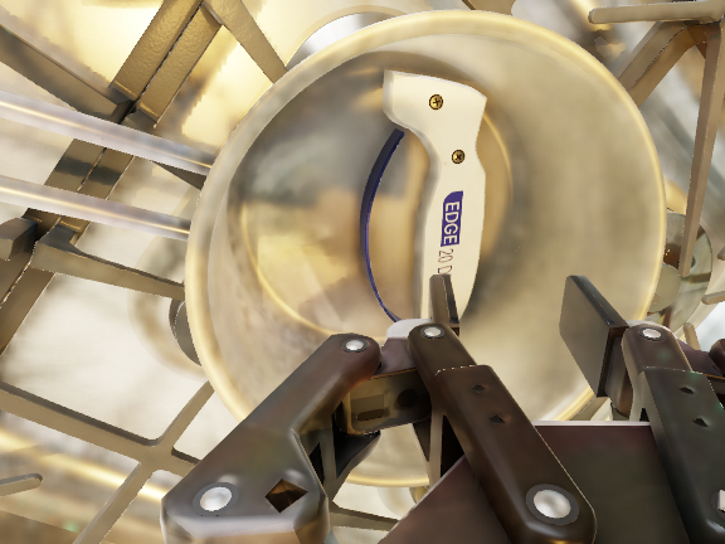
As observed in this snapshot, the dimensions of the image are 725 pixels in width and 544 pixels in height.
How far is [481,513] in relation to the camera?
2.90 inches

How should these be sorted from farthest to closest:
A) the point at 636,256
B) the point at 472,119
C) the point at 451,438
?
the point at 472,119 > the point at 636,256 > the point at 451,438

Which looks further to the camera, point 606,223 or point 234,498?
point 606,223

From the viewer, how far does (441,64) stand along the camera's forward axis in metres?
0.235

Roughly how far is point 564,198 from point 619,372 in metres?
0.133

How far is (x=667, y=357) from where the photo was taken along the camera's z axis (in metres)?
0.105

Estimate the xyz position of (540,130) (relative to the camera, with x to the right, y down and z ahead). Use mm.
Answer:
(83, -66, 226)

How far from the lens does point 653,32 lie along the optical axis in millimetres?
290

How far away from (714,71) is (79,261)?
362 millimetres

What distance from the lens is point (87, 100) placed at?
8.93 inches

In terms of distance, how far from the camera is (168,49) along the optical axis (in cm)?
25.0

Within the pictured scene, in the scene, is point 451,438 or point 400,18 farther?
point 400,18

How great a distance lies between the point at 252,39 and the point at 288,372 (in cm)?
14.9

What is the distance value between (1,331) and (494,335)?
26.1cm

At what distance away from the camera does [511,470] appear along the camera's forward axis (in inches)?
2.84

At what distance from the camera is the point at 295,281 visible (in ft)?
0.869

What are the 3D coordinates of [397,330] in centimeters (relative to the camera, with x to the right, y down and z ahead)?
(0.9, 1.6, 13.2)
